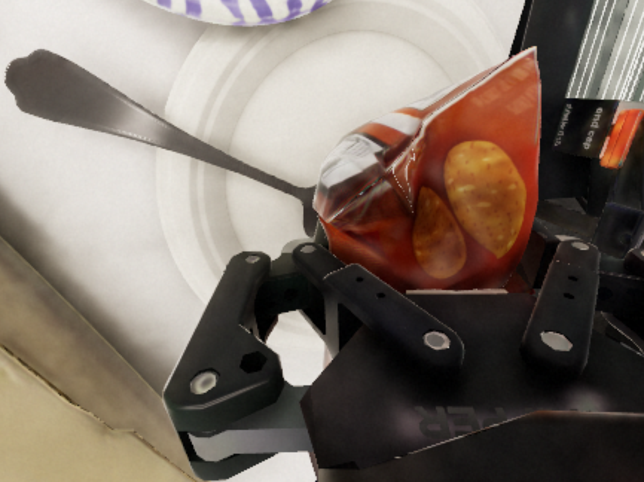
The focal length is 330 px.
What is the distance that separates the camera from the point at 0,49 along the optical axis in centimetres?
13.0

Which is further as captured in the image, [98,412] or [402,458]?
[98,412]

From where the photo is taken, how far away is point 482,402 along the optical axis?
0.06 meters

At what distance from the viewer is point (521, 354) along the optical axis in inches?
2.81

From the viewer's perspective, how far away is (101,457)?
13.5 cm

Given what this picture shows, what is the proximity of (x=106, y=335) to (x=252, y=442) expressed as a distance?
15.5 centimetres

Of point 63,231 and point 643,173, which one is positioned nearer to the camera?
point 63,231

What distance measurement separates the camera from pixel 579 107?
0.22 m

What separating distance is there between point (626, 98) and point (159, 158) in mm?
282

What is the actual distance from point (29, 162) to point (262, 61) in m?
0.11

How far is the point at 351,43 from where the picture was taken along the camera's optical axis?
166 mm

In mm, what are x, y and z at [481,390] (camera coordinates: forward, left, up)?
(66, -33, -31)

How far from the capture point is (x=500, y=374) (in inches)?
2.71

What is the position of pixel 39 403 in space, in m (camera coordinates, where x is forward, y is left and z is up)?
(0.119, 0.094, -0.055)

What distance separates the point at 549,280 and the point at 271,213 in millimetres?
140

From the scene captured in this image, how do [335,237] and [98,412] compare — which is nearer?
[335,237]

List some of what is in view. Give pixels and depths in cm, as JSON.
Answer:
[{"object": "silver cake server", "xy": [46, 79], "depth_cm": 11.1}]

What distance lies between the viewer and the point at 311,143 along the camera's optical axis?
7.12 inches
